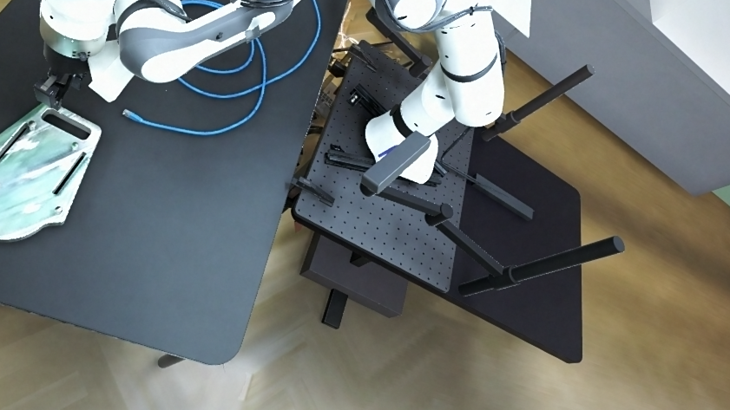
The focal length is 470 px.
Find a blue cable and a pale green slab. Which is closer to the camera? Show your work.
Blue cable: at (133, 115), depth ≈ 100.0 cm
Pale green slab: at (29, 165), depth ≈ 85.9 cm
Compare the depths: 85.9 < 100.0
Closer to the camera: pale green slab
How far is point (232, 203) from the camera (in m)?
1.054
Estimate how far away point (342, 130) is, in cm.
127.4
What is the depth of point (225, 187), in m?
1.060
